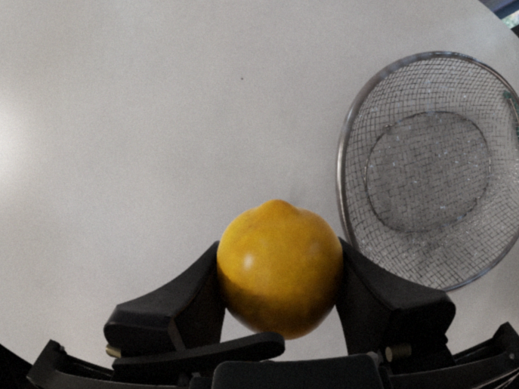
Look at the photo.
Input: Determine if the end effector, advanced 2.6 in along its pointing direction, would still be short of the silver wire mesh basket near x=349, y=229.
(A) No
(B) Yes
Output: (A)
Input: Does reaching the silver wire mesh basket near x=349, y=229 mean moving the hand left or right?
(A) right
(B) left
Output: (A)
